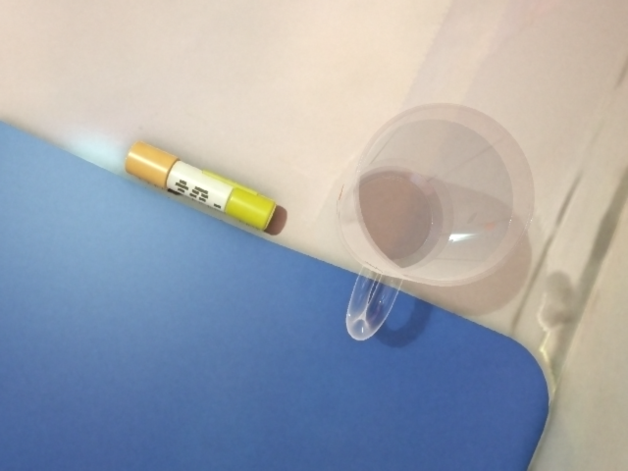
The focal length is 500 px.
further back: the clear cup at pixel (450, 199) or the point at (277, 29): point at (277, 29)
the point at (182, 429) depth value (inches): 12.2
distance camera to the yellow orange cylinder at pixel (171, 167) (inches): 12.0
